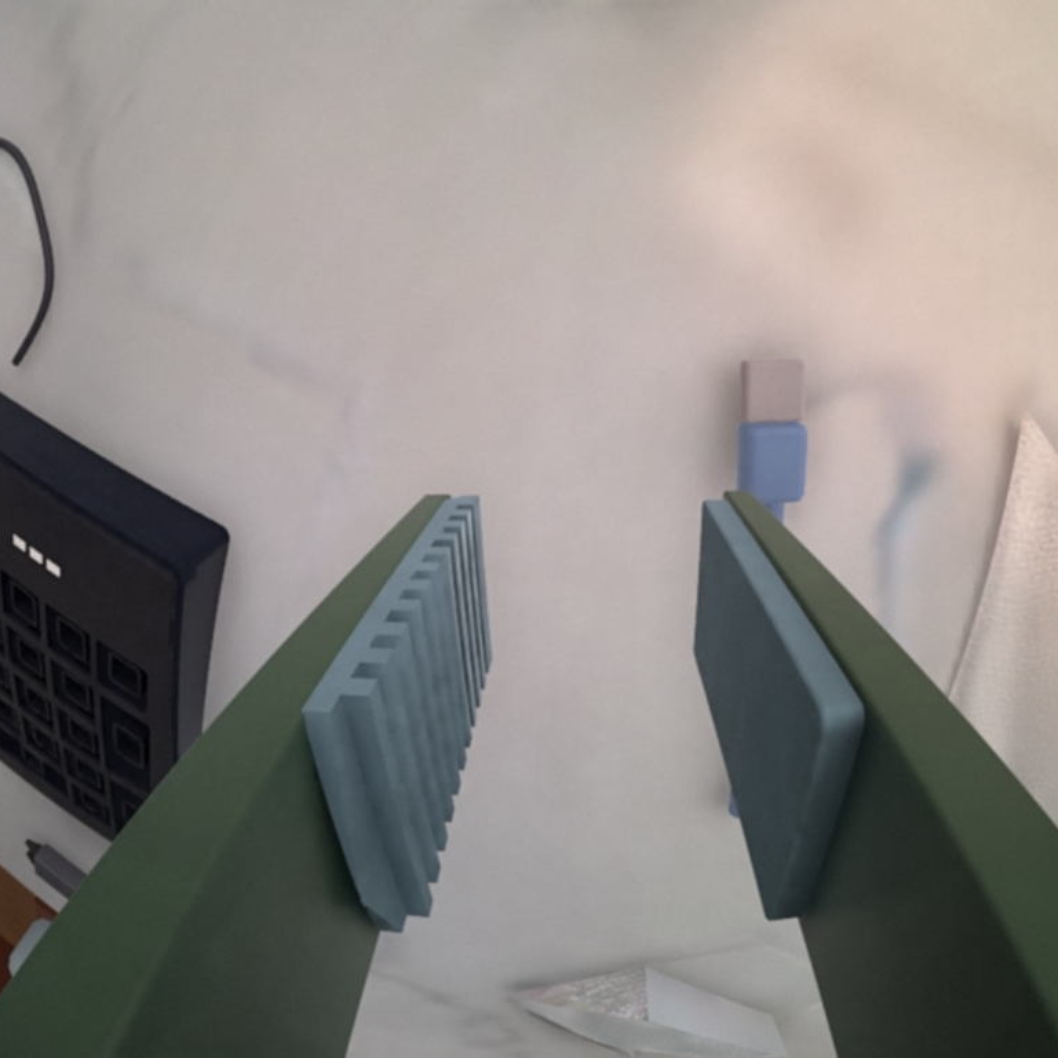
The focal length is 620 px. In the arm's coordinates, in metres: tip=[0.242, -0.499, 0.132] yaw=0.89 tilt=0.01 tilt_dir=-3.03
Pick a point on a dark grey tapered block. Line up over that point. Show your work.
Dark grey tapered block: pixel (57, 872)
Where the gripper would land: (589, 490)
Gap right in the image ≈ -0.231 m
Gap up in the image ≈ -0.159 m
Image right, in the arm's axes = (cos(yaw), sin(yaw)) = (cos(0.89), sin(0.89)) = (0.629, 0.777)
Image up, in the arm's axes = (-sin(yaw), cos(yaw)) = (-0.777, 0.629)
Move = gap right × image right + gap up × image up = -0.231 × (0.629, 0.777) + (-0.159) × (-0.777, 0.629) = (-0.022, -0.279) m
Target = tip + move = (0.242, -0.499) + (-0.022, -0.279) = (0.220, -0.778) m
Distance to move = √((-0.022)² + (-0.279)²) = 0.280 m
Lined up before the move (within 0.02 m)? 0.280 ≥ 0.02, so no
